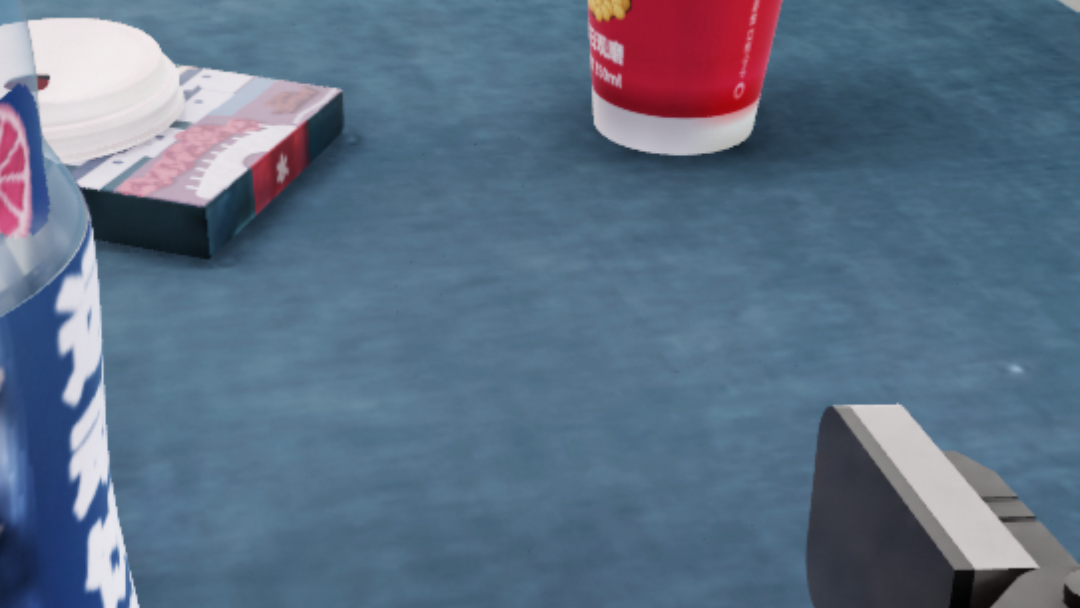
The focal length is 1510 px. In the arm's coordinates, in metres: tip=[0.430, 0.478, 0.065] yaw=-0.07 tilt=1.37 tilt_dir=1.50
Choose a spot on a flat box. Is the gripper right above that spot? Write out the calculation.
Flat box: pixel (228, 164)
Spot straight below the gripper: below the picture
Error right in the picture ≈ -0.047 m
Error up in the picture ≈ 0.287 m
Picture right, in the arm's axes = (cos(yaw), sin(yaw)) = (cos(-0.07), sin(-0.07)) = (0.998, -0.070)
Picture up, in the arm's axes = (-sin(yaw), cos(yaw)) = (0.070, 0.998)
Move = error right * picture right + error up * picture up = -0.047 * (0.998, -0.070) + 0.287 * (0.070, 0.998) = (-0.027, 0.290) m
Goal = tip + move = (0.430, 0.478) + (-0.027, 0.290) = (0.403, 0.768) m
Distance to move = sqrt((-0.027)^2 + 0.290^2) = 0.291 m
Lined up (within 0.02 m)? 0.291 >= 0.02, so no
